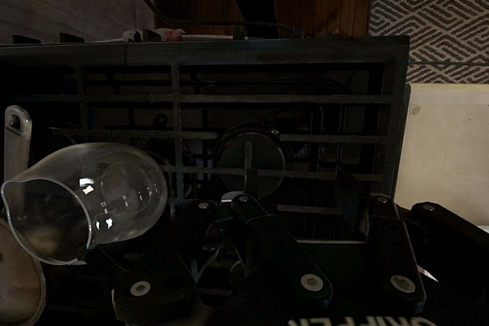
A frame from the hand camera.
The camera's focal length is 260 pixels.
Input: How much more must the gripper move forward for its fingers to be level with the saucepan located at [11, 157]? Answer in cm. A rough figure will do. Answer in a sentence.
Output: It's 13 cm.
Input: Is the separation between the glass coffee carafe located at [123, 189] and the tool tip below 10 cm?
Output: No
Input: From the wrist camera view, is the stove grate located at [48, 58] on the gripper's left side?
Output: Yes
Input: Measure the sideways offset of the saucepan located at [11, 157] from the jaws. Answer in cm. A rough figure will do. Answer in a sentence.
Output: It comes to 31 cm left.
Input: From what the wrist cam shows, up or down to be dead-on the stove grate located at [48, 58]? Answer in a sentence.
Output: Camera frame says up.
Input: would 14 cm of forward travel leave the gripper short of the stove grate located at [48, 58]
Output: Yes
Input: Gripper-frame vertical error to point [90, 60]? Answer in cm. A rough figure will do. Answer in a sentence.
Output: It's 7 cm up.
Input: Identify whether point [90, 60] is left or right of the gripper in the image. Tell me briefly.
Output: Left.
